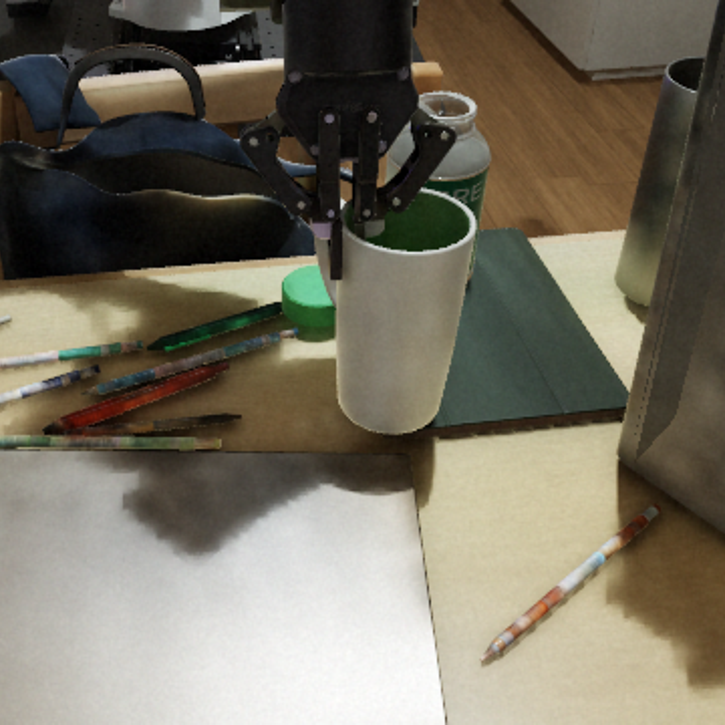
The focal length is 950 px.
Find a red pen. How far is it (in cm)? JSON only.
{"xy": [186, 381], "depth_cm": 73.4}
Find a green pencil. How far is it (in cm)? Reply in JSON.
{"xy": [121, 442], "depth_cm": 68.6}
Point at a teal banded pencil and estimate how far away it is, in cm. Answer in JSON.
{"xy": [23, 359], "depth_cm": 76.1}
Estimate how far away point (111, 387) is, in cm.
73.6
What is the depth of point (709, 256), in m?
0.540
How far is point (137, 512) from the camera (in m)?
0.615
